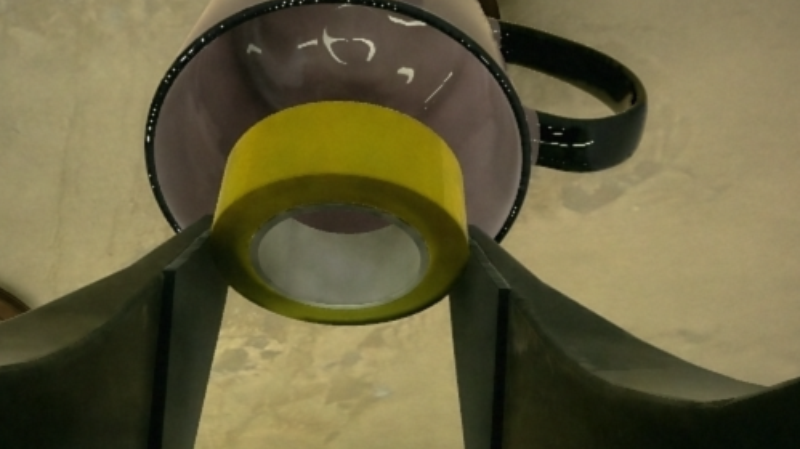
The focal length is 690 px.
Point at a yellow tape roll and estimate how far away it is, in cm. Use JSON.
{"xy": [287, 276], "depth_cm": 13.6}
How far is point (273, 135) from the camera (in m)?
0.120
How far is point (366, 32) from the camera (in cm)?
22.7
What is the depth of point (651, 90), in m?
0.254
